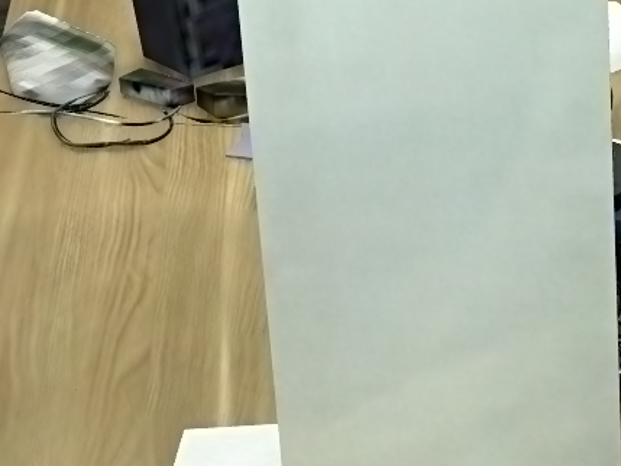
The distance between the camera and the point at (287, 358) comes out to 2.09 m.
Along the camera's viewing axis, the point at (560, 248) is 2.04 m out.
Straight-line distance, the point at (465, 132) to the point at (261, 311): 0.74 m.
The distance from the camera to the point at (115, 57) is 3.47 m.
From the point at (560, 248) to the point at (287, 358) it is 0.25 m.
The depth at the point at (465, 132) is 2.00 m.
In this image, the depth of the point at (128, 300) is roughly 2.75 m.
The range from the camera to the point at (610, 180) is 2.01 m.
